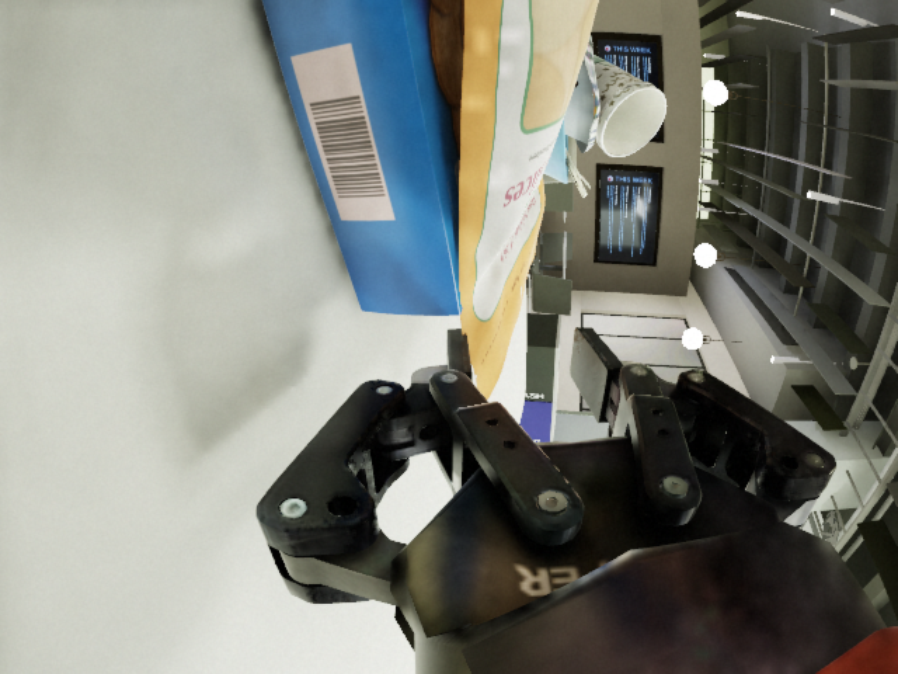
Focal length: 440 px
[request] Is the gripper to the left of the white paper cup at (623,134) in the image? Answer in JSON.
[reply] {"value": true}
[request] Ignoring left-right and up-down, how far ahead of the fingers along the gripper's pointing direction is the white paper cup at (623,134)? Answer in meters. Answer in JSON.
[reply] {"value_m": 0.308}
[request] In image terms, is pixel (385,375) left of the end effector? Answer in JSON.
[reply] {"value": true}
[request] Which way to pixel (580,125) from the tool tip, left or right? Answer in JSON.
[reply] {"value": "right"}
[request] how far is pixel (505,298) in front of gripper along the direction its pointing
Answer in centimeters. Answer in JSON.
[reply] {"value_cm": 3.7}
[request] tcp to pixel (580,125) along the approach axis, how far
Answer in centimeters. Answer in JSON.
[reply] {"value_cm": 27.4}
